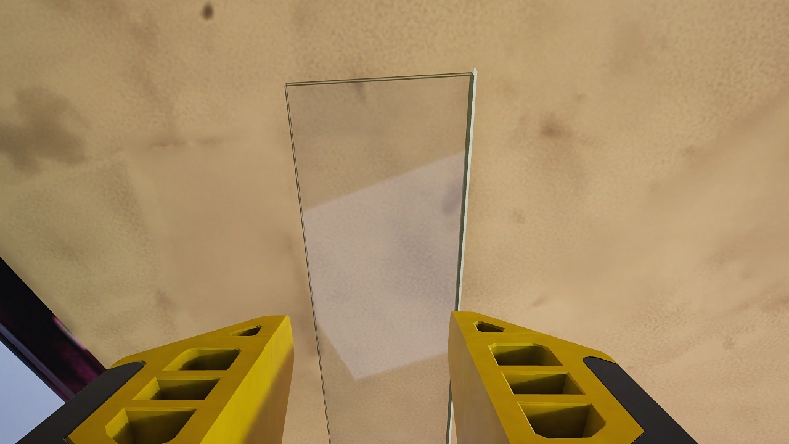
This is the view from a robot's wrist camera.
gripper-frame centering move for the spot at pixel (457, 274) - 2.7 centimeters right / 3.0 centimeters down
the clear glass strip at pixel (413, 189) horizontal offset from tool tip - 1.1 centimeters right
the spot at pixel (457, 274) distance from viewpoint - 20.8 centimeters
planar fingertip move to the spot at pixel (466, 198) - 2.9 centimeters right / 0.0 centimeters up
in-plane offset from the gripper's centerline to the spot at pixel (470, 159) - 2.9 centimeters right / 1.4 centimeters up
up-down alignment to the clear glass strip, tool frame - 0.3 centimeters up
